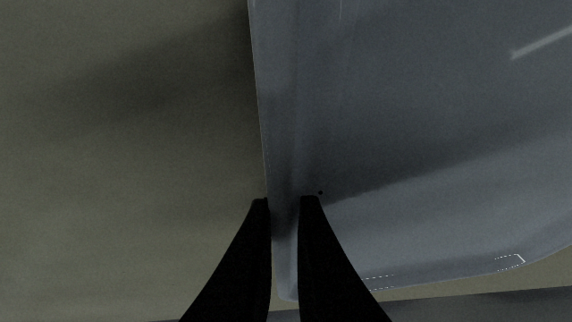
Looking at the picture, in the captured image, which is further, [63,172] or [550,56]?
[63,172]

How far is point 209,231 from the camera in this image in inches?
7.69

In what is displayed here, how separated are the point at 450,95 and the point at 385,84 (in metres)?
0.022

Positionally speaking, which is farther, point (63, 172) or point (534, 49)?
point (63, 172)

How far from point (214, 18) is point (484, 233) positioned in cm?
19.6

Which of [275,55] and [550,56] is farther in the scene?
[550,56]

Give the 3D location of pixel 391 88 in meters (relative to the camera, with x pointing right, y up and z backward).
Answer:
(0.028, 0.019, -0.075)

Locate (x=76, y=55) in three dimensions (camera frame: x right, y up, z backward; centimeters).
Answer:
(-6.7, 3.4, -9.1)

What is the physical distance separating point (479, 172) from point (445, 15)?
0.262 feet

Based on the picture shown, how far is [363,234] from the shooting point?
152mm

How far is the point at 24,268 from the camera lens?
0.850 feet

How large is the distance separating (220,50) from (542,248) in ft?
0.799

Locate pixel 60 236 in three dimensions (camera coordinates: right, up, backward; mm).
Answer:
(-161, -54, -203)

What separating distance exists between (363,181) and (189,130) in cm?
7.4

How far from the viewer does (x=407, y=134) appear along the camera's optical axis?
91 mm

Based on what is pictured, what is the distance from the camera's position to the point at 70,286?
0.306 meters

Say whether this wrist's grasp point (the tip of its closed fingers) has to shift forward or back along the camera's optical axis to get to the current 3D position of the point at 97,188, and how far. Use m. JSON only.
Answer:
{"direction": "forward", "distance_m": 0.043}

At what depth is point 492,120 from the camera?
0.298ft

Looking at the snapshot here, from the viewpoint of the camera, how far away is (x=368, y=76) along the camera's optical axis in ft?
0.232

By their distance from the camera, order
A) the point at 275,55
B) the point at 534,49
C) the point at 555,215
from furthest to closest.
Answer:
the point at 555,215, the point at 534,49, the point at 275,55

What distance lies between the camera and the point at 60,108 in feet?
0.357

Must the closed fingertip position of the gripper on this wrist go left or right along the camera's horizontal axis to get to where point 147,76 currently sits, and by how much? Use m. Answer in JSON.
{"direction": "left", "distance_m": 0.047}

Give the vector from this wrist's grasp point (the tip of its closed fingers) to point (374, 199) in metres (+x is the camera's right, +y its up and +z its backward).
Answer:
(0.038, 0.006, -0.012)

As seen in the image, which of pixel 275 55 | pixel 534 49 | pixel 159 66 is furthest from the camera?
pixel 159 66

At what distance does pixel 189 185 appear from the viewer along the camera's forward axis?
0.151 meters

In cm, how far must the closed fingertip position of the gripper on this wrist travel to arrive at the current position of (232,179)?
4.7

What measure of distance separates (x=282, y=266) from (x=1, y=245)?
0.229 meters
